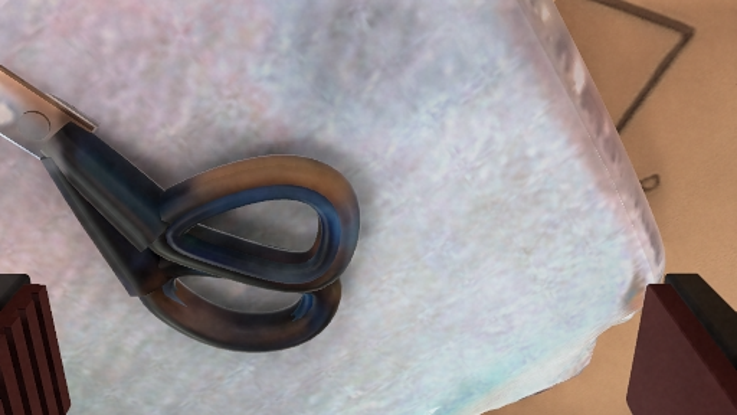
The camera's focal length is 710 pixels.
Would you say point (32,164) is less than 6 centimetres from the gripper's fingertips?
No

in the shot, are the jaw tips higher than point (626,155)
No

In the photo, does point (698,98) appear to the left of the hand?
No

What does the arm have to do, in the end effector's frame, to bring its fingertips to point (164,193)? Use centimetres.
Left by 5.4 centimetres / down by 1.7 centimetres / forward by 8.3 centimetres

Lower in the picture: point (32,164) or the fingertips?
The fingertips

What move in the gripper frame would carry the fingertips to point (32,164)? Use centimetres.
Left by 9.2 centimetres / down by 1.0 centimetres / forward by 8.9 centimetres

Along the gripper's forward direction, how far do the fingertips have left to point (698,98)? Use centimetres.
About 21.8 centimetres

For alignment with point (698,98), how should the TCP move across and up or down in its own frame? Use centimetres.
Right by 15.4 centimetres / down by 2.6 centimetres

